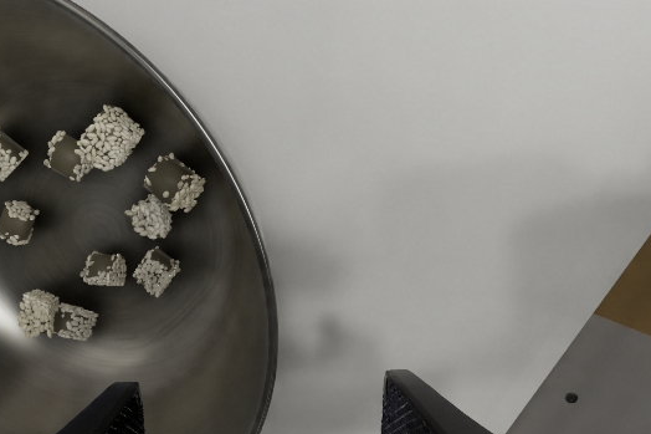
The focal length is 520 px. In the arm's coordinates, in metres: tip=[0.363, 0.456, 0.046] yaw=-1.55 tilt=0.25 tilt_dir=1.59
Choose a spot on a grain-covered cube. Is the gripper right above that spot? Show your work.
Grain-covered cube: at (62, 142)
Spot straight below the gripper: (327, 229)
Offset right in the picture ≈ -0.117 m
Offset up in the picture ≈ 0.041 m
Picture right, in the arm's axes = (cos(yaw), sin(yaw)) = (cos(-1.55), sin(-1.55)) = (0.021, -1.000)
Picture up, in the arm's axes = (-sin(yaw), cos(yaw)) = (1.000, 0.021)
Move = offset right × picture right + offset up × picture up = -0.117 × (0.021, -1.000) + 0.041 × (1.000, 0.021) = (0.039, 0.118) m
New position = tip + move = (0.363, 0.456) + (0.039, 0.118) = (0.402, 0.574) m
Distance to move = √(0.039² + 0.118²) = 0.124 m
Lined up (within 0.02 m)? 0.124 ≥ 0.02, so no
